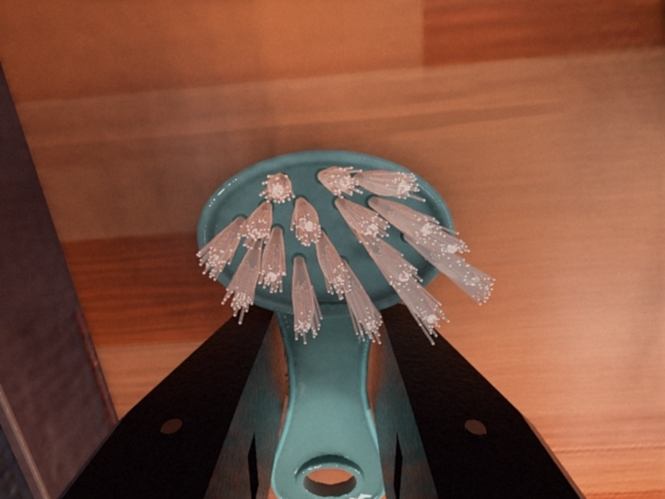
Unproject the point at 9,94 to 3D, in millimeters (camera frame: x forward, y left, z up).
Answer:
(78, 73, 35)

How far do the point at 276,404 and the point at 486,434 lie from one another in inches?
1.69

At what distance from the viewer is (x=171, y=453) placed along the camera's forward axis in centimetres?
3.4

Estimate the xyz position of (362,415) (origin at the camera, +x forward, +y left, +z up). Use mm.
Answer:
(78, -7, -38)

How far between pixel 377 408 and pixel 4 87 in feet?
0.352

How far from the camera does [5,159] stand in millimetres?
76

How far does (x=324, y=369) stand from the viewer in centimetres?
7.1

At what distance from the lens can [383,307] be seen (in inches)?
2.41

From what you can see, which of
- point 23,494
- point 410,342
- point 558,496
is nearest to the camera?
point 558,496

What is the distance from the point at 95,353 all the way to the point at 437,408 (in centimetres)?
9.9

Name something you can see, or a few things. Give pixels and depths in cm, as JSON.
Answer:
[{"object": "teal brush", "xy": [324, 293], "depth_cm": 6.3}]

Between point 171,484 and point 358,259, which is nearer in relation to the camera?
point 171,484

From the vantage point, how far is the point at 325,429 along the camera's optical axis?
83 millimetres

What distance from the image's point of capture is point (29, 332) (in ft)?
0.257

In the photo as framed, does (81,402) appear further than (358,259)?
Yes

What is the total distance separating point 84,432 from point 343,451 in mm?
69

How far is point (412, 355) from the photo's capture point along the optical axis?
50 mm

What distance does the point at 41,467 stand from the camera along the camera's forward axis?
0.258 ft
